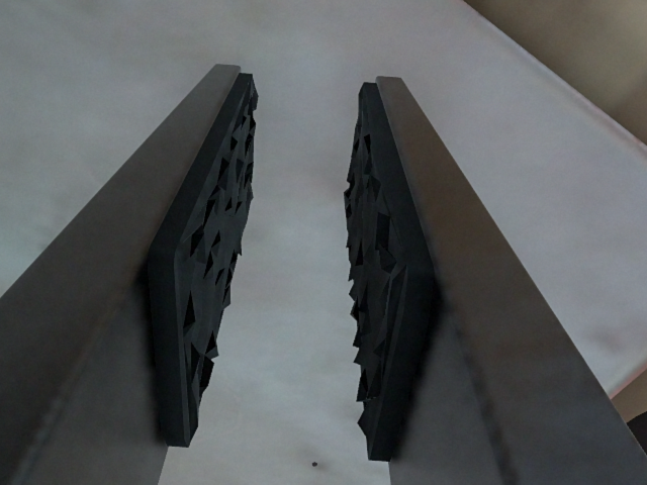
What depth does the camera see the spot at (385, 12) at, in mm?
121 millimetres

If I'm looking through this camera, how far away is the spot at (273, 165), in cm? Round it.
14 centimetres

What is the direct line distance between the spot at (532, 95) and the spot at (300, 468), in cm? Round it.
14 centimetres

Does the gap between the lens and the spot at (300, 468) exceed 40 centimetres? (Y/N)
N

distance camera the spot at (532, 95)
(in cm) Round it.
13 centimetres

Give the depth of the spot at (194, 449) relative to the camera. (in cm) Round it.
18 centimetres

